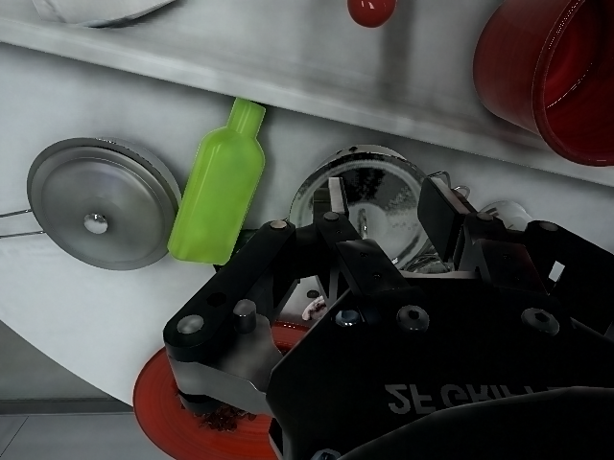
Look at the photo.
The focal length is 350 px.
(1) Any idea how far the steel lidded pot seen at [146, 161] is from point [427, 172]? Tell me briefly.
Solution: Roughly 7.7 inches.
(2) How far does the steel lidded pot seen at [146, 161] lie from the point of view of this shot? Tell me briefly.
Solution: Roughly 8.9 inches.
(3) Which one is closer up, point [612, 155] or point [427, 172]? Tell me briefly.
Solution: Point [612, 155] is closer to the camera.
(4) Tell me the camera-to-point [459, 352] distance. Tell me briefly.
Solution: It's 2.9 inches away.
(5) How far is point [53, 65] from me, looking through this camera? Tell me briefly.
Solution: The depth is 8.7 inches.
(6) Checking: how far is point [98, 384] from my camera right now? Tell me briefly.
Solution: Roughly 14.7 inches.
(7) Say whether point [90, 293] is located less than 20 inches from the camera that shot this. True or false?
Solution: True.
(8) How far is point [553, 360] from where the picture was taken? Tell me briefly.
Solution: Estimated at 2.6 inches.
